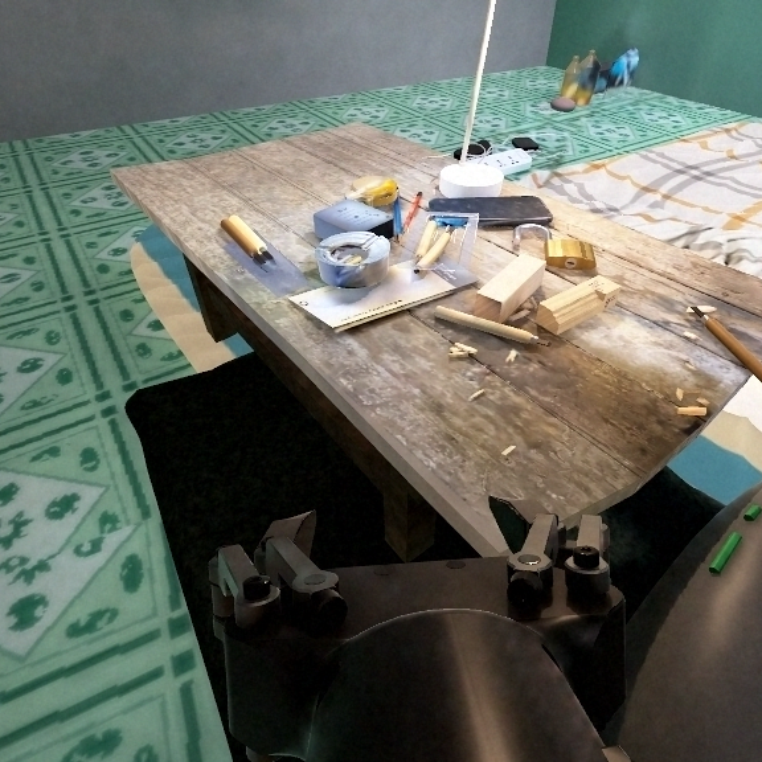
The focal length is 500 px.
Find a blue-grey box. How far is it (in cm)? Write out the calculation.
Position in the image: (352, 209)
Edges: (313, 218), (393, 218)
Size in pixels = 393 - 313 = 80 px
True size ≈ 10.6 cm
Distance from the camera = focal length × true size / size in pixels = 500 × 10.6 / 80 = 66.2 cm
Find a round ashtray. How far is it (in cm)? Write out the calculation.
Position in the image: (357, 257)
Edges: (317, 259), (388, 259)
Size in pixels = 388 - 317 = 71 px
True size ≈ 8.1 cm
Distance from the camera = focal length × true size / size in pixels = 500 × 8.1 / 71 = 57.0 cm
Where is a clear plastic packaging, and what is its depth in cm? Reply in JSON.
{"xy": [441, 266], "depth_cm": 58.3}
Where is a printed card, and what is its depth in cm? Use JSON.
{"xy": [369, 299], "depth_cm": 56.1}
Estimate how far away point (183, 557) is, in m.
0.617
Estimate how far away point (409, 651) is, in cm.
7.9
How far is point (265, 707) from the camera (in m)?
0.102
